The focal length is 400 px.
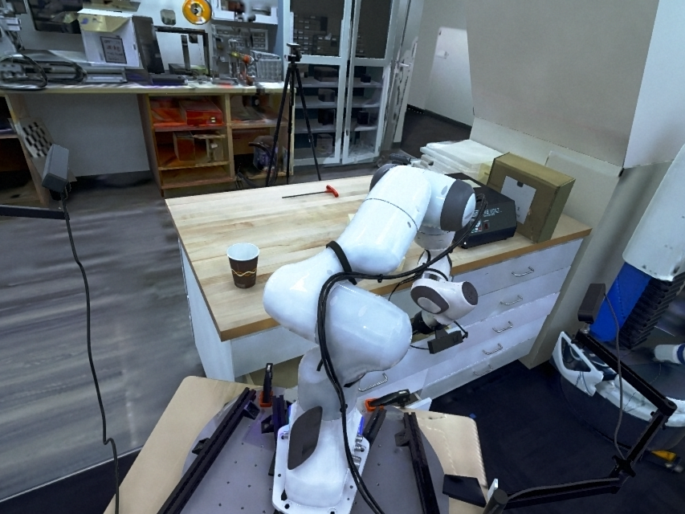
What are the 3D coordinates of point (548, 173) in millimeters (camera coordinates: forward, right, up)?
(1486, 777, 312)

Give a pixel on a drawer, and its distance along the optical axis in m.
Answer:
(509, 299), 1.675 m

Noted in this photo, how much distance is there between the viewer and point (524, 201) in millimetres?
1547

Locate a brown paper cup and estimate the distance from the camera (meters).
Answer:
(243, 278), 1.130 meters

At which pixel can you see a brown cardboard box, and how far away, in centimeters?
(544,185), 146.1 centimeters

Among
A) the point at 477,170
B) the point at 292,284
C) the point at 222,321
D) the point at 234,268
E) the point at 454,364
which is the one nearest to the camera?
the point at 292,284

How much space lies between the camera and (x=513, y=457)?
1728 millimetres

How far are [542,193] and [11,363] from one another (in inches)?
96.83

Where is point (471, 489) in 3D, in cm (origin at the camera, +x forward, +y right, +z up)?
(77.2, 25.2, -45.1)

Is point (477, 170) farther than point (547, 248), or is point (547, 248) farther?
point (477, 170)

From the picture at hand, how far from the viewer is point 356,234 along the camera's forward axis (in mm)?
646

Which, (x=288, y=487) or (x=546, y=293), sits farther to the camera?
(x=546, y=293)

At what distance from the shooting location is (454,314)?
1112mm

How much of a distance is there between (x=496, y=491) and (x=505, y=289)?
1029 mm

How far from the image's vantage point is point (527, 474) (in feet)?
5.471

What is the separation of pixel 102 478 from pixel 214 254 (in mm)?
999

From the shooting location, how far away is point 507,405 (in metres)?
1.960

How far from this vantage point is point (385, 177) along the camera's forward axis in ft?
2.313

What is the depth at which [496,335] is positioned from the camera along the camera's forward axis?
5.831ft

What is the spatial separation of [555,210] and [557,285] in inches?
20.36

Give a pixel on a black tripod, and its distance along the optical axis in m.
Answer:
(295, 58), 2.509 m
